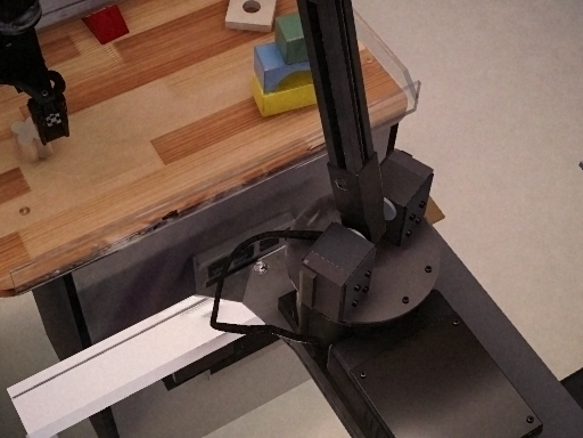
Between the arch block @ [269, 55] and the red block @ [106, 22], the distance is eighteen centimetres.
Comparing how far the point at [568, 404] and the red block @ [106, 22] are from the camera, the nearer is the point at [568, 404].
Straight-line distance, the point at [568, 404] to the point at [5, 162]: forty-nine centimetres.
